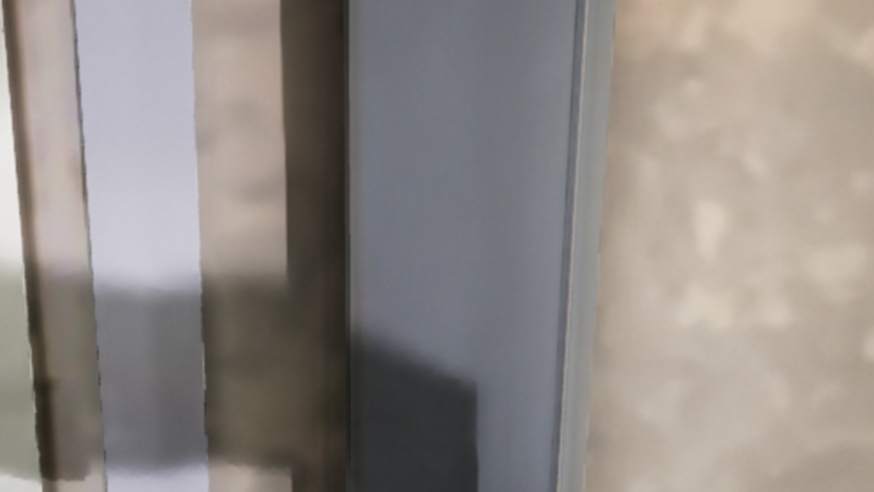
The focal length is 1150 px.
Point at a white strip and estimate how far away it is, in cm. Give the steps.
Pixel: (154, 23)
Edge pixels: (88, 222), (198, 217)
Apparent span = sqrt((198 - 88)**2 + (222 - 217)**2) = 110 px
Physical span ~ 2.0 cm
Depth = focal length * physical span / apparent span = 1150 * 2.0 / 110 = 20.9 cm
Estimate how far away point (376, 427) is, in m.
0.198
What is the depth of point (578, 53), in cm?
18.6
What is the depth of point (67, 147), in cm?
20.4
